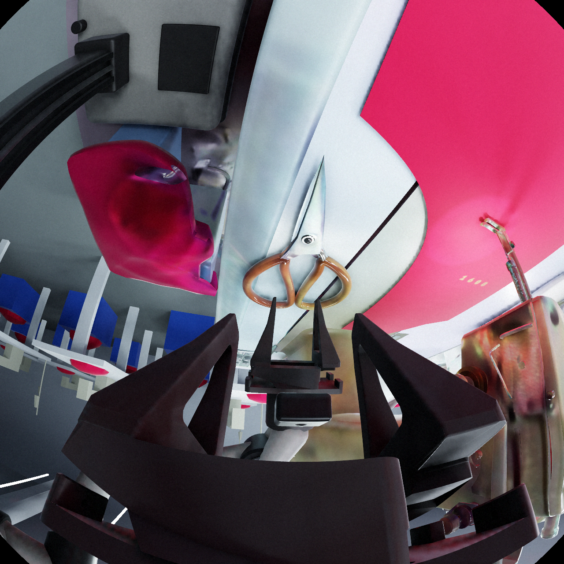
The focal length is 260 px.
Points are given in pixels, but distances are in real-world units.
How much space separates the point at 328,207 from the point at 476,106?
5.08 inches

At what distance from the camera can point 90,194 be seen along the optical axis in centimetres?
57.8

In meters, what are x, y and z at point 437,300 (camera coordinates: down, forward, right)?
(0.026, 0.312, 0.212)

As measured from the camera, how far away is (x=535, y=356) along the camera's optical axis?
3.88 inches

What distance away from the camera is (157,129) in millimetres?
693

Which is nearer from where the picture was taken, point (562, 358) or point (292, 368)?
point (562, 358)

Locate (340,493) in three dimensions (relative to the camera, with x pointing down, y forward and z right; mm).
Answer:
(35, 32, 10)

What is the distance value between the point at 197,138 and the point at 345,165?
0.947 m

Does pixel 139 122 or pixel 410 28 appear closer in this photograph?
pixel 410 28

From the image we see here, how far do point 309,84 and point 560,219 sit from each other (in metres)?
0.277

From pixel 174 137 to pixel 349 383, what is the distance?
0.917m

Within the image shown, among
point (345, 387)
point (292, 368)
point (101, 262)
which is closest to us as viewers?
point (292, 368)

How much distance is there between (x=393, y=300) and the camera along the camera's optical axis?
31.4 cm

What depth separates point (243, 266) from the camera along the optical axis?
275 mm

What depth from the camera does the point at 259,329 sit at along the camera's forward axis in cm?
42.7

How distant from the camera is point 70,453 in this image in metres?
0.034

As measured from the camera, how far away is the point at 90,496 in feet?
0.112
